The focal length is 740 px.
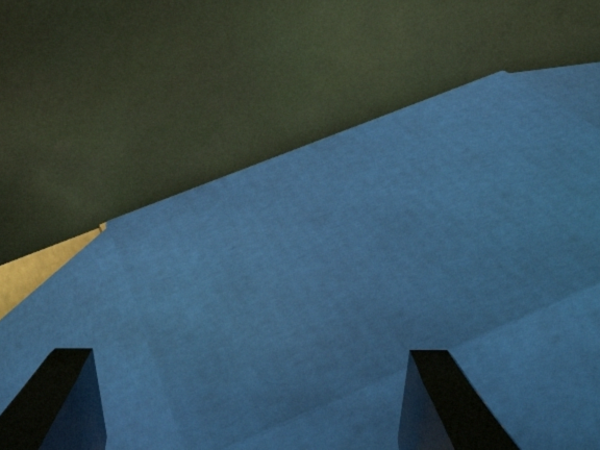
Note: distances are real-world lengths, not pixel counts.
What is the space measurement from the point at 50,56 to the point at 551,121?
0.681 feet

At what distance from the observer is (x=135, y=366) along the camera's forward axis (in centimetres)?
22.2

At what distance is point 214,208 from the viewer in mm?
277

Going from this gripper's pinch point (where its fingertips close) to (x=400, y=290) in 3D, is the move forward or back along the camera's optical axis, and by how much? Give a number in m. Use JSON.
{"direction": "forward", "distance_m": 0.105}

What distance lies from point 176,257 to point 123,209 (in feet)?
0.156

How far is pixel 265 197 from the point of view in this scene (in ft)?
0.909

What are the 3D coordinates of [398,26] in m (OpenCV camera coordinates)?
(0.043, -0.088, 0.330)

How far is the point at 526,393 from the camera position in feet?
0.665

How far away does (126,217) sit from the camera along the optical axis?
28.3 centimetres

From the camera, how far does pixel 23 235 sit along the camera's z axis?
287mm

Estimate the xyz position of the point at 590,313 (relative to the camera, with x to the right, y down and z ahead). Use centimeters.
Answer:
(8.1, 2.5, 21.2)

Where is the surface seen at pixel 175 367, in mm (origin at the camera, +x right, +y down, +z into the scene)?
(-37, 42, 218)

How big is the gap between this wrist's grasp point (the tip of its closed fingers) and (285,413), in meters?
0.080

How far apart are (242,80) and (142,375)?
0.146 metres

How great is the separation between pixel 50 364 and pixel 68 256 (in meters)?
0.177

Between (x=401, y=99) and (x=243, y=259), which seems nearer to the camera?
(x=243, y=259)

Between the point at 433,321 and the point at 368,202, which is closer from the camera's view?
the point at 433,321

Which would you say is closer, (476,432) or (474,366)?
(476,432)

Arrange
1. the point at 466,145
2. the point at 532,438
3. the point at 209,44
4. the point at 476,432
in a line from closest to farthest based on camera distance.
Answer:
the point at 476,432, the point at 532,438, the point at 466,145, the point at 209,44

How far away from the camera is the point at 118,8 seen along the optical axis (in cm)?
32.7

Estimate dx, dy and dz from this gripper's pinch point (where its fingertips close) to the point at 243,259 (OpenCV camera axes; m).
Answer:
(-0.011, -0.016, 0.129)

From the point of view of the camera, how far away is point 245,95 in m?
0.314

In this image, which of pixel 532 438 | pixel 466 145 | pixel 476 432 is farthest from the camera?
pixel 466 145

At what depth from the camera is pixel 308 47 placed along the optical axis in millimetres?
324

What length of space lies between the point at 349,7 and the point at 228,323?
17.0cm

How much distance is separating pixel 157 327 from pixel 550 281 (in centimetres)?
11.9

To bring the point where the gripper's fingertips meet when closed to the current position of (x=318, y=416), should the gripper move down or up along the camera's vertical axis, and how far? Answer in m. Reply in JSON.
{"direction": "down", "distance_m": 0.023}
